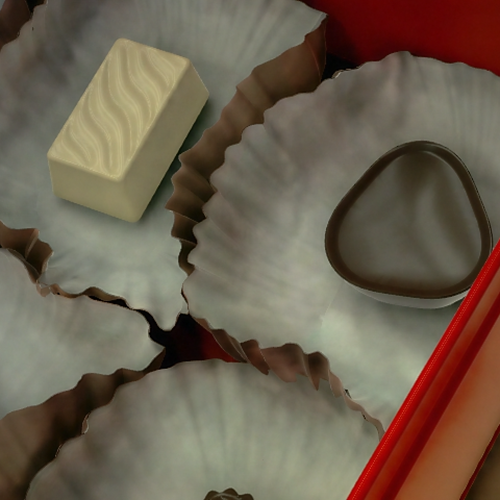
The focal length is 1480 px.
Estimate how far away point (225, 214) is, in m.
0.294
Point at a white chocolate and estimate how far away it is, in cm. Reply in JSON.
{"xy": [105, 173], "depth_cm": 30.2}
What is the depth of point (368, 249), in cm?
29.0
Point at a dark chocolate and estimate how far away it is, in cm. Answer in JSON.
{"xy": [372, 235], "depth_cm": 29.2}
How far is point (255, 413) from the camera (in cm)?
28.5
